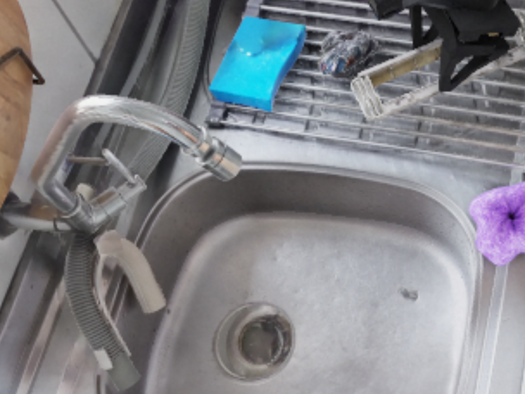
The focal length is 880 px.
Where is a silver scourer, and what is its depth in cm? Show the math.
Position in the image: (337, 61)
Edge pixels: (348, 29), (348, 79)
Size in pixels = 79 − 29 = 50 px
True size ≈ 5.4 cm
Distance from the camera = focal length × true size ÷ size in pixels = 880 × 5.4 ÷ 50 = 95.0 cm
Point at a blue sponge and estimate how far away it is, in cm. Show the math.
Position in the image: (259, 47)
Edge pixels: (237, 103), (278, 21)
Size in pixels = √((278 − 237)² + (103 − 21)²) = 92 px
True size ≈ 10.8 cm
Distance from the camera = focal length × true size ÷ size in pixels = 880 × 10.8 ÷ 92 = 103.3 cm
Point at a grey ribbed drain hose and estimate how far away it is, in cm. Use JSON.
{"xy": [92, 330], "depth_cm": 81.9}
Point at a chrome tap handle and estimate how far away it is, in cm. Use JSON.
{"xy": [133, 190], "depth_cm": 84.3}
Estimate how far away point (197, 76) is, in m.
1.027
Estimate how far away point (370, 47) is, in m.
0.943
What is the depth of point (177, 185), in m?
0.968
